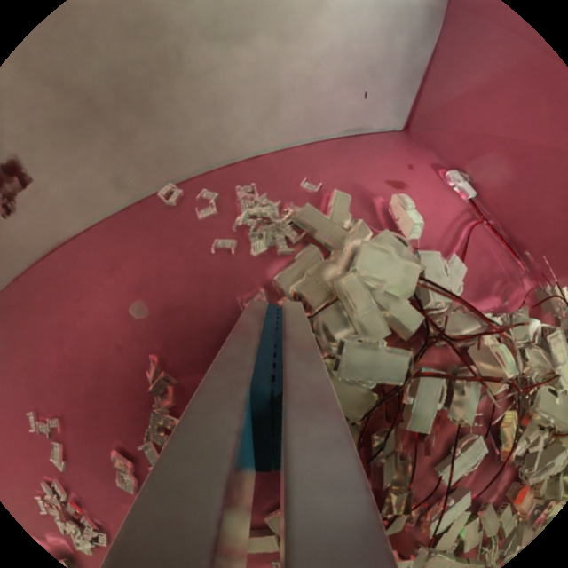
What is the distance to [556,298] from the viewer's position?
0.089 m

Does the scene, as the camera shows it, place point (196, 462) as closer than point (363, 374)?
Yes

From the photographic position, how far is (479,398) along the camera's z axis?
75 mm

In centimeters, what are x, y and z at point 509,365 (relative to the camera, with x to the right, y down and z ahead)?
(9.1, 3.3, 6.6)

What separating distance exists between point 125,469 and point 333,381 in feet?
0.316

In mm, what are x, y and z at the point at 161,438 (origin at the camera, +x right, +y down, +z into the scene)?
(-50, 63, 78)

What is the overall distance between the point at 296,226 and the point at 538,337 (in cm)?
14.7

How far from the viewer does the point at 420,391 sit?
0.082 metres

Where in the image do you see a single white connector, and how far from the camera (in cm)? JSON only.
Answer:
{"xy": [466, 188], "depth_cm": 13.9}

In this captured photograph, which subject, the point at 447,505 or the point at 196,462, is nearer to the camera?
the point at 196,462

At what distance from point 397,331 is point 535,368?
80 mm

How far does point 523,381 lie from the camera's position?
0.278 ft

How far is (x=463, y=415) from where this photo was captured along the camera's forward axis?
2.64 inches

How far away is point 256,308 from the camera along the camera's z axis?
70 millimetres

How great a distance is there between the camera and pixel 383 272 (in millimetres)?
88

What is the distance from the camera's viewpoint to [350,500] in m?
0.014

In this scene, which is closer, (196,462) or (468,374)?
(196,462)

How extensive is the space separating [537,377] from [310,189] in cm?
15.9
